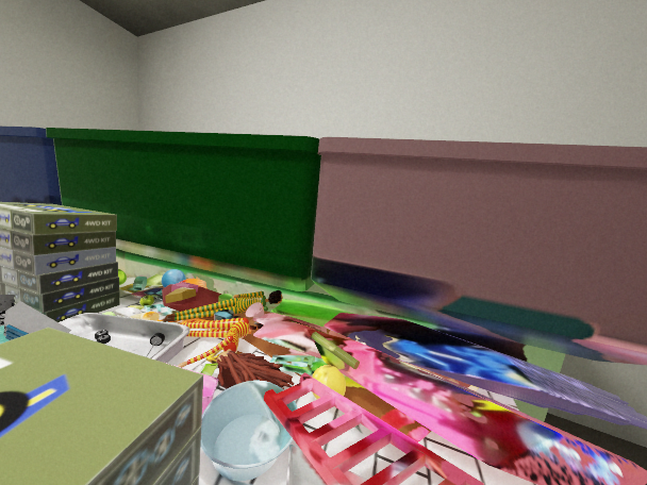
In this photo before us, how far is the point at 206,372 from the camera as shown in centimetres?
37.5

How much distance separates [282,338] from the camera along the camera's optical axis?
18.31 inches

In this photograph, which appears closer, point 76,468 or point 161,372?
point 76,468

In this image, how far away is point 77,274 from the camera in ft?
1.663

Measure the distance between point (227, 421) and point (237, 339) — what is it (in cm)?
14.9

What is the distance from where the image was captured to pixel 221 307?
1.956 feet

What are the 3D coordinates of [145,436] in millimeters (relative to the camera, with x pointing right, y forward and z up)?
(-90, 114, -97)

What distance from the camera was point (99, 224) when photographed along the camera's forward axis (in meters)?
0.533

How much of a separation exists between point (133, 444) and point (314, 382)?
0.291 metres

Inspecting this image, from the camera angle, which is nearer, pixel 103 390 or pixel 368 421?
pixel 103 390

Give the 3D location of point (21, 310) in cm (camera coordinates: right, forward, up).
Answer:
(-35.4, 26.4, -7.9)

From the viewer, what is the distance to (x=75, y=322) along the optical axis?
46.4 cm

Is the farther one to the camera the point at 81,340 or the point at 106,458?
the point at 81,340

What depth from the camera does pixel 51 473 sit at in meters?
0.092

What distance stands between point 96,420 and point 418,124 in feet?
6.021

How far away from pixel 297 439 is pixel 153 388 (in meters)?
0.209

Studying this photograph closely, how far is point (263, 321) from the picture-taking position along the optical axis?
1.715ft
